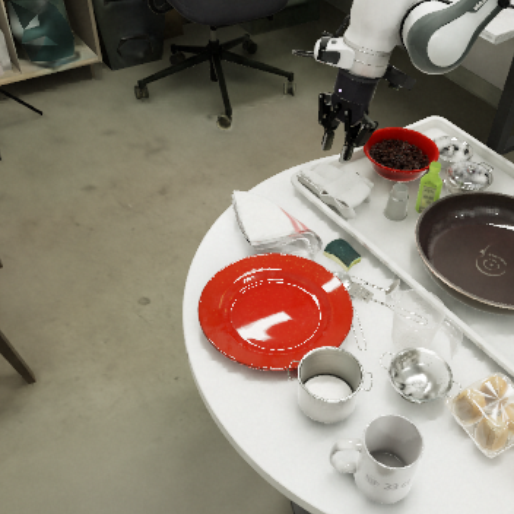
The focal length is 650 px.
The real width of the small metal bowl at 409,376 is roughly nine centimetres.
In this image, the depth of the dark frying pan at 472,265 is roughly one hundred twenty-two centimetres.
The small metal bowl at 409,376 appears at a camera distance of one hundred two centimetres.
